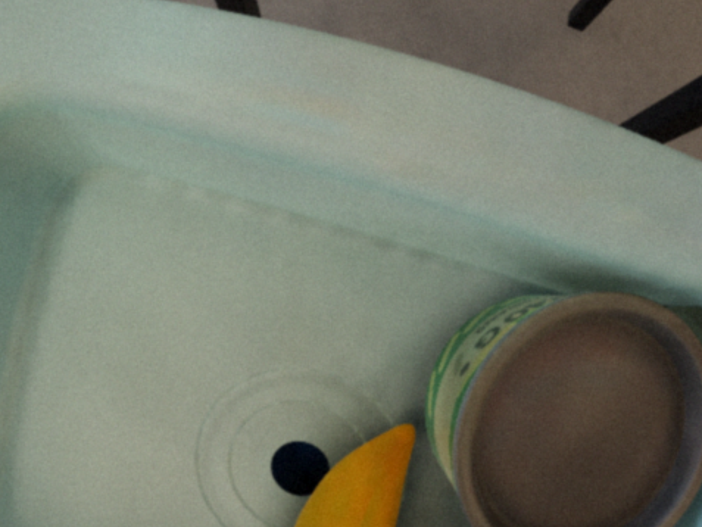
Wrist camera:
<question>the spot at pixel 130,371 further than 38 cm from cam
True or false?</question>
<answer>false</answer>
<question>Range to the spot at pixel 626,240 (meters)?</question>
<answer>roughly 0.110 m</answer>
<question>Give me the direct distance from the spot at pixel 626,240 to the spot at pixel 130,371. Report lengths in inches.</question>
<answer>roughly 5.6 in</answer>
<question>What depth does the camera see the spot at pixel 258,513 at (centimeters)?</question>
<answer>roughly 16.4 cm</answer>
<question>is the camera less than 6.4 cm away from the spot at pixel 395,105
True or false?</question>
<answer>false</answer>
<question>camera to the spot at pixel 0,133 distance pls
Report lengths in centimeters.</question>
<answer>roughly 11.9 cm</answer>
